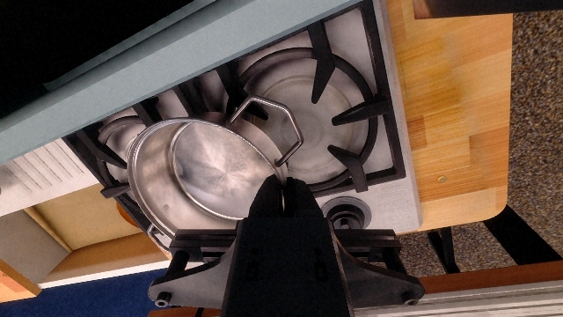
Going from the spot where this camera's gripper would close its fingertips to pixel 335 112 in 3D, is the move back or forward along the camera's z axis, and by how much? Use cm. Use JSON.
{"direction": "forward", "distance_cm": 3.4}

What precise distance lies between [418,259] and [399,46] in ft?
3.576

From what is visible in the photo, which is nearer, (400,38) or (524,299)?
(400,38)

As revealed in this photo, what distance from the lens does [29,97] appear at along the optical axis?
0.504 feet

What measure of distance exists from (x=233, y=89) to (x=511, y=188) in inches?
40.19

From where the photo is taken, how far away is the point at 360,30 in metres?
0.156

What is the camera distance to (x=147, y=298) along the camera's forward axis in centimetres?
106.2

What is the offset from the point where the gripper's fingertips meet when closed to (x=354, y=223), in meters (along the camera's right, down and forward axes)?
(0.065, 0.040, 0.074)

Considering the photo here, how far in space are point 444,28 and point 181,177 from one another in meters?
0.207

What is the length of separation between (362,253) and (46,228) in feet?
2.013

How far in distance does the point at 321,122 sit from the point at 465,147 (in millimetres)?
124

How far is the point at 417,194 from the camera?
217 mm

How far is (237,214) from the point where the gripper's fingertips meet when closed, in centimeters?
5.4

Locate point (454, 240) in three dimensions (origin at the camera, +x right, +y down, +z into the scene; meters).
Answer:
(0.670, 0.319, 0.931)

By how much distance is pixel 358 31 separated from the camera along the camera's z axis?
0.512ft

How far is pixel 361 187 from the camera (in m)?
0.192

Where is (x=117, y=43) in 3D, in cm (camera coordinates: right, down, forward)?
(-9.6, -6.7, 14.0)

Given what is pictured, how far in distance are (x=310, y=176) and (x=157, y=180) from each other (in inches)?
4.83

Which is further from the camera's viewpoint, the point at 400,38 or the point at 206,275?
the point at 400,38

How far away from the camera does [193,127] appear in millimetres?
151

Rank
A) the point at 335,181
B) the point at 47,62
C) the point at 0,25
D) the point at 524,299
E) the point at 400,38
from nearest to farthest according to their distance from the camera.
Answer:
the point at 0,25, the point at 47,62, the point at 400,38, the point at 335,181, the point at 524,299

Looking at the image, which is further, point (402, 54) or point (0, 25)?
point (402, 54)

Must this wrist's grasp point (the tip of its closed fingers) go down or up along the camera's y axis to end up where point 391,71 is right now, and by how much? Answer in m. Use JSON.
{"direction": "up", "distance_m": 0.078}

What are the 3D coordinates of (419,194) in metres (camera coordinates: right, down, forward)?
(0.130, 0.034, 0.226)

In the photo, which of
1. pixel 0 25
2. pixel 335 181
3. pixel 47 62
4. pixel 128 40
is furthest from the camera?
pixel 335 181

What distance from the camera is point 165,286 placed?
0.279 ft

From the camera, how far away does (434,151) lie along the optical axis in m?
0.203
